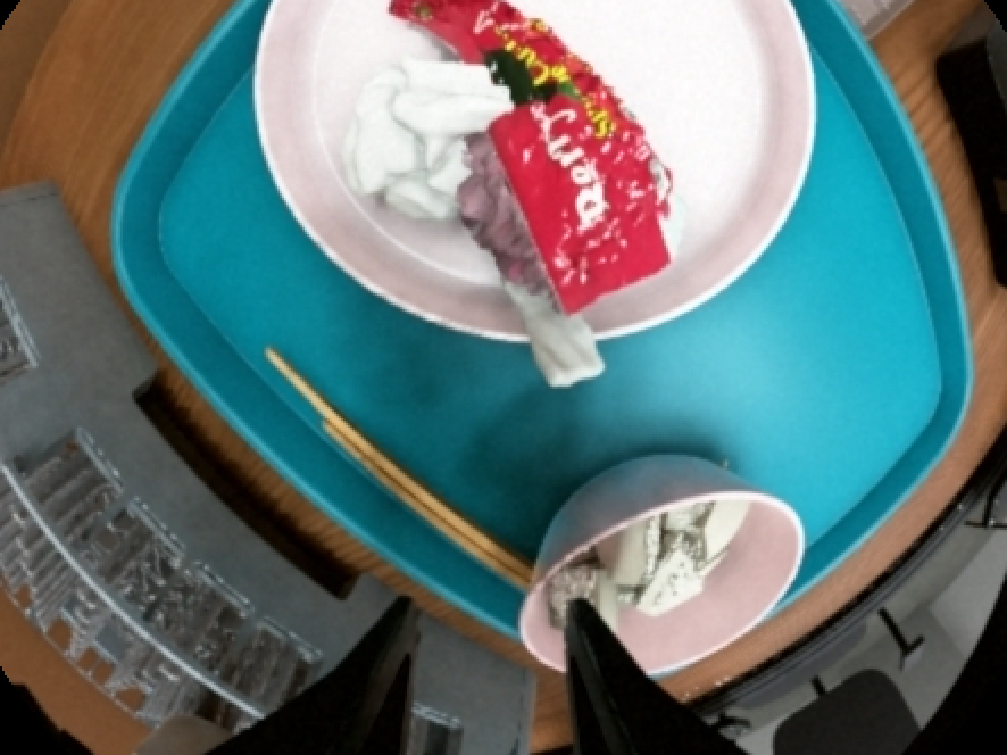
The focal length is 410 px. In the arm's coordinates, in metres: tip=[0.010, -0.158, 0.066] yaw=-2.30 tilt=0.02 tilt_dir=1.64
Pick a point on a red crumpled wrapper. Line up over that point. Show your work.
Red crumpled wrapper: pixel (569, 151)
Spot straight below the gripper: (498, 458)
Error right in the image ≈ 0.017 m
Error up in the image ≈ 0.108 m
Image right, in the arm's axes = (cos(yaw), sin(yaw)) = (cos(-2.30), sin(-2.30)) = (-0.666, -0.746)
Image up, in the arm's axes = (-sin(yaw), cos(yaw)) = (0.746, -0.666)
Move = error right × image right + error up × image up = 0.017 × (-0.666, -0.746) + 0.108 × (0.746, -0.666) = (0.069, -0.085) m
Goal = tip + move = (0.010, -0.158) + (0.069, -0.085) = (0.079, -0.243) m
Length of the move = √(0.069² + (-0.085)²) = 0.109 m
Lined up before the move (within 0.02 m)? 0.109 ≥ 0.02, so no
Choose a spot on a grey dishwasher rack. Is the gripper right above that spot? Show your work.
Grey dishwasher rack: pixel (48, 335)
Spot straight below the gripper: (498, 458)
Error right in the image ≈ -0.201 m
Error up in the image ≈ 0.066 m
Image right, in the arm's axes = (cos(yaw), sin(yaw)) = (cos(-2.30), sin(-2.30)) = (-0.666, -0.746)
Image up, in the arm's axes = (-sin(yaw), cos(yaw)) = (0.746, -0.666)
Move = error right × image right + error up × image up = -0.201 × (-0.666, -0.746) + 0.066 × (0.746, -0.666) = (0.183, 0.106) m
Goal = tip + move = (0.010, -0.158) + (0.183, 0.106) = (0.193, -0.052) m
Length of the move = √(0.183² + 0.106²) = 0.211 m
Lined up (within 0.02 m)? 0.211 ≥ 0.02, so no
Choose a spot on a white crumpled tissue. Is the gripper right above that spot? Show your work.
White crumpled tissue: pixel (419, 105)
Spot straight below the gripper: (498, 458)
Error right in the image ≈ -0.017 m
Error up in the image ≈ 0.120 m
Image right, in the arm's axes = (cos(yaw), sin(yaw)) = (cos(-2.30), sin(-2.30)) = (-0.666, -0.746)
Image up, in the arm's axes = (-sin(yaw), cos(yaw)) = (0.746, -0.666)
Move = error right × image right + error up × image up = -0.017 × (-0.666, -0.746) + 0.120 × (0.746, -0.666) = (0.101, -0.067) m
Goal = tip + move = (0.010, -0.158) + (0.101, -0.067) = (0.111, -0.225) m
Length of the move = √(0.101² + (-0.067)²) = 0.121 m
Lined up (within 0.02 m)? 0.121 ≥ 0.02, so no
